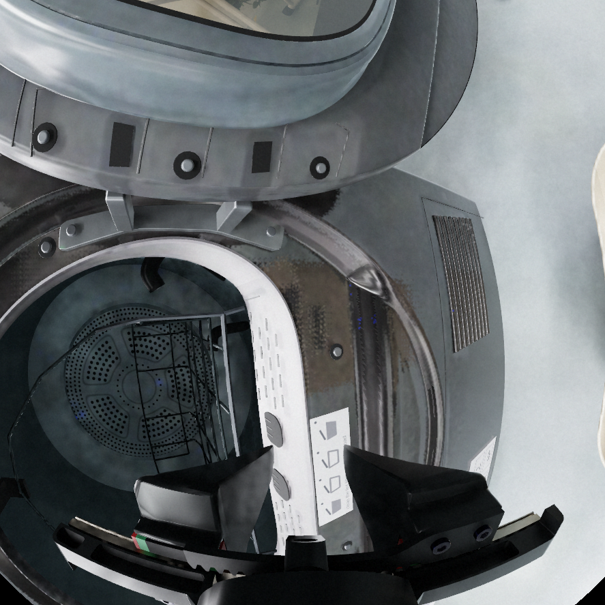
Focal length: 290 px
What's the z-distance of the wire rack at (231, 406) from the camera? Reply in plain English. Its depth is about 26.4 cm.
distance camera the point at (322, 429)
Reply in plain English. Around 22.9 cm.
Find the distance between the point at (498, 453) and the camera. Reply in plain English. Looks like 37.3 cm.
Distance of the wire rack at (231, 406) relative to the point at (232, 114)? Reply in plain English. It's about 24.6 cm.
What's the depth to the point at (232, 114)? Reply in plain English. It's 10.6 cm away.
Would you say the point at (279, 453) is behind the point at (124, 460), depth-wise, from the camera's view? No.
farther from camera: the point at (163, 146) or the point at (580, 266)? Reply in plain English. It's the point at (580, 266).
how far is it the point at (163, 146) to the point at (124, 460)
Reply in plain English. It comes to 72.6 cm.
